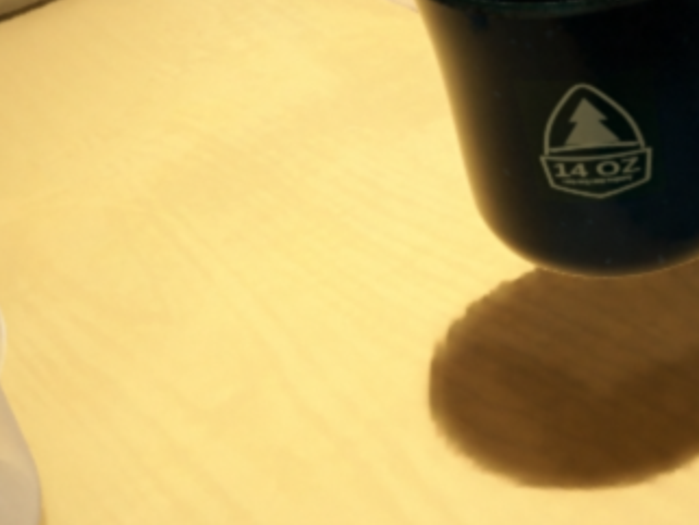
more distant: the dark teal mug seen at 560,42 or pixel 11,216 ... Pixel 11,216
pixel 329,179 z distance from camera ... 55.0 centimeters
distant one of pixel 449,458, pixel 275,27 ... Pixel 275,27
